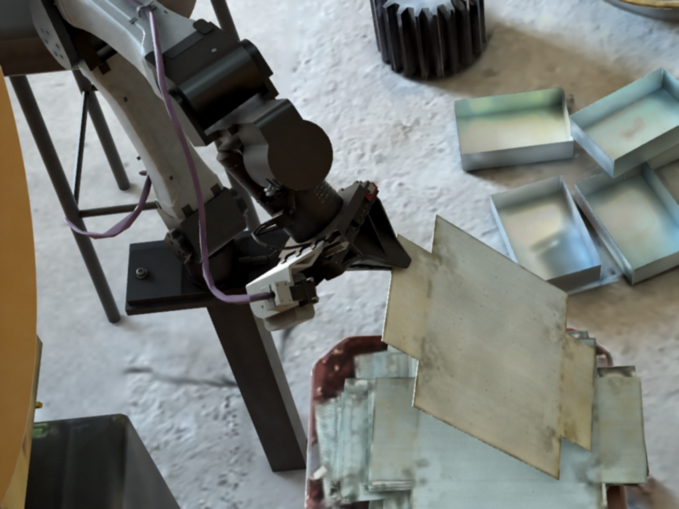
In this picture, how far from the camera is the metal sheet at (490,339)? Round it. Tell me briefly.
In this image, the depth of the metal sheet at (490,339) is roughly 4 feet.
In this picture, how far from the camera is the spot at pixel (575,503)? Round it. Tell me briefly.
In this image, the depth of the spot at pixel (575,503) is roughly 4 feet.
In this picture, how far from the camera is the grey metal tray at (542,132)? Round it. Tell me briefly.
In this image, the depth of the grey metal tray at (542,132) is roughly 7 feet.
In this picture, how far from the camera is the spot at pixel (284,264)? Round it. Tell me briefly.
In this image, the depth of the spot at pixel (284,264) is roughly 4 feet.
